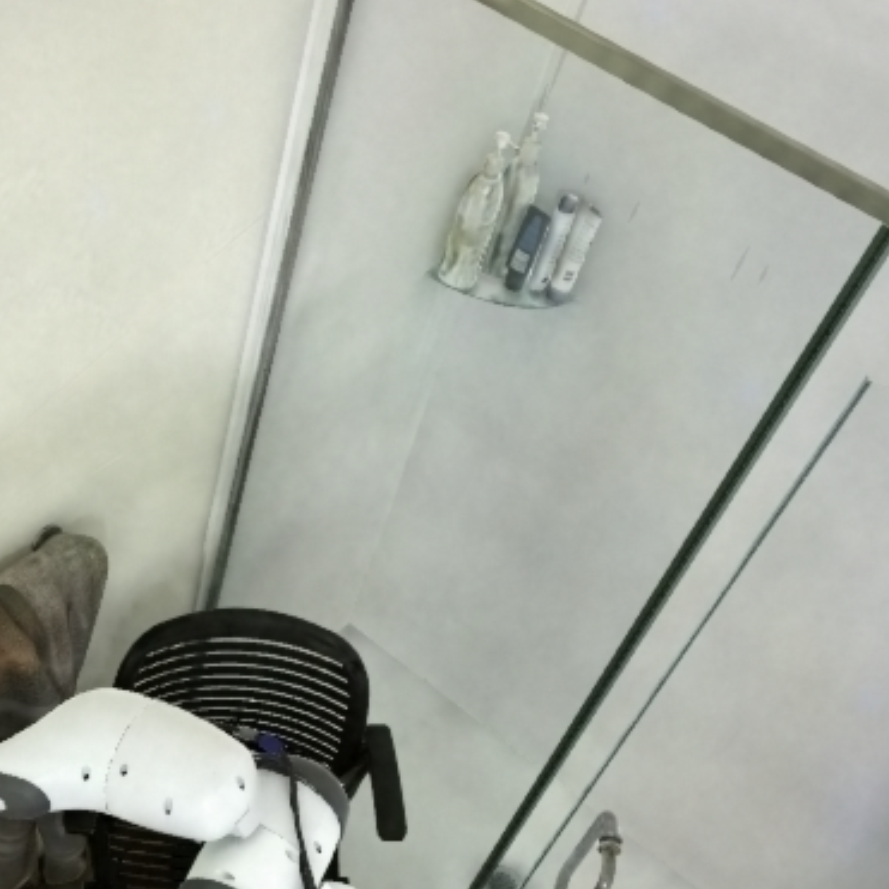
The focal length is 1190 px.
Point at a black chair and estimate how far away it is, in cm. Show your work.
Position in the image: (262, 624)
Edges: (160, 623), (397, 758)
Span in the image = sqrt((397 - 160)^2 + (758 - 623)^2) = 273 px
Physical span: about 49.8 cm
Distance = focal length * physical span / span in the image = 1190 * 49.8 / 273 = 217.1 cm
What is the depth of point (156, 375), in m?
1.75
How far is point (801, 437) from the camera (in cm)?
222.6
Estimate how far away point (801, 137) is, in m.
1.97
